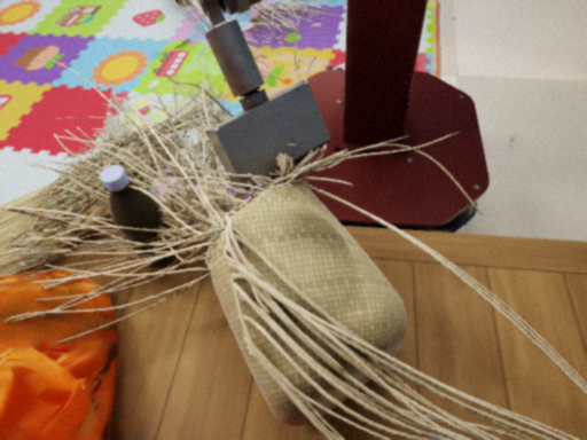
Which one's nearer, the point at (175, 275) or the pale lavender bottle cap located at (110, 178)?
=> the pale lavender bottle cap located at (110, 178)
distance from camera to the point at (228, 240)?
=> 41.6 centimeters
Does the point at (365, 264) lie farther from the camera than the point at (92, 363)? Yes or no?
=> no
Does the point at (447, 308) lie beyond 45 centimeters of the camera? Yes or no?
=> yes
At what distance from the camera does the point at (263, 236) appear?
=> 43.2 centimeters
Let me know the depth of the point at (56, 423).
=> 48.5 centimeters
